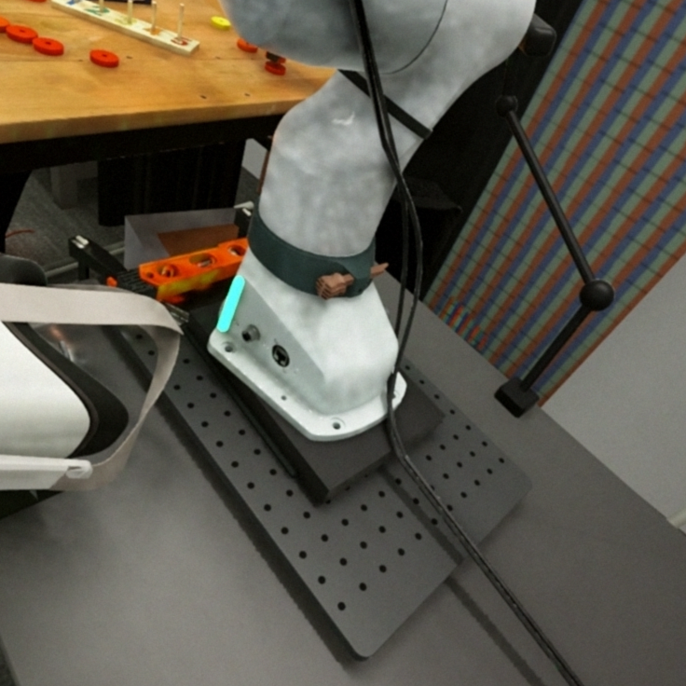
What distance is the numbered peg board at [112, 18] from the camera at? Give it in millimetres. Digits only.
819
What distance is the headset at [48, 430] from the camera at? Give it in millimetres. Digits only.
319
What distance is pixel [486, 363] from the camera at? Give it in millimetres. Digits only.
738
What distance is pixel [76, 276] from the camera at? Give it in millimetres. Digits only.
1603
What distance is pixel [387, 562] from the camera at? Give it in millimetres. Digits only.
459
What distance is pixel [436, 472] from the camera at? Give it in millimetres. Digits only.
544
